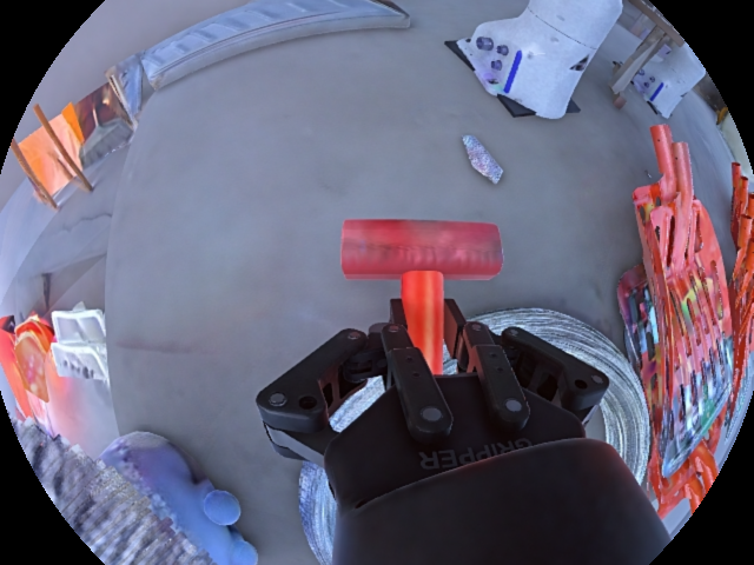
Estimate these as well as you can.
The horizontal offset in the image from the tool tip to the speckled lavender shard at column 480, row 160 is 3.6 in to the right.
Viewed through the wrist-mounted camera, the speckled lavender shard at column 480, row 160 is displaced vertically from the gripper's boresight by 4.5 in up.
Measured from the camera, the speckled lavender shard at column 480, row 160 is 10.8 in away.
